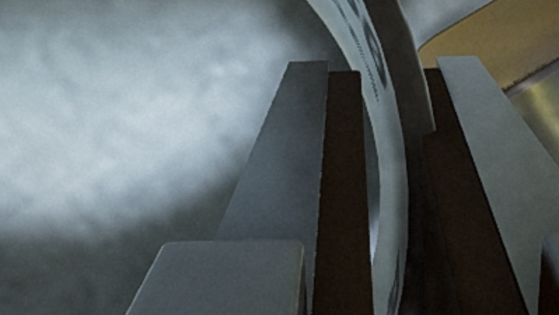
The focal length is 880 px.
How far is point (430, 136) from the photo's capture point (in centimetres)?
6.4

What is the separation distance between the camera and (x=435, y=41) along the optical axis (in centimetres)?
12.6

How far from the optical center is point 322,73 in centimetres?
7.9

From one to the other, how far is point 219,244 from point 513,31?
97mm

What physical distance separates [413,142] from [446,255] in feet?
0.06

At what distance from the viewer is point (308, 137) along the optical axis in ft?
0.21

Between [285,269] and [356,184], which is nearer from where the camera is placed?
[285,269]

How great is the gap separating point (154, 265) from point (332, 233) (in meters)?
0.02

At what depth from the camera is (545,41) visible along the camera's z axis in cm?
12.5

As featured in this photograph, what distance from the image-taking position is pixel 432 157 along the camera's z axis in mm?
60

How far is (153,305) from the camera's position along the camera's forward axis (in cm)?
3.3

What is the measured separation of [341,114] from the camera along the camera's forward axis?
0.228 ft

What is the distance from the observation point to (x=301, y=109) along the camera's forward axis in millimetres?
70

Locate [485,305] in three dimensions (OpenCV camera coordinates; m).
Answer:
(0.010, 0.007, 0.042)

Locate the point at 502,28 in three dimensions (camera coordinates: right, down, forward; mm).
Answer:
(32, -18, 125)

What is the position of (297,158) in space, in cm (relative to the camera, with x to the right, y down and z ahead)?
(0.1, 0.0, 6.0)

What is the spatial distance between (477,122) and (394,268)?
0.02m

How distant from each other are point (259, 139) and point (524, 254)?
0.080 feet
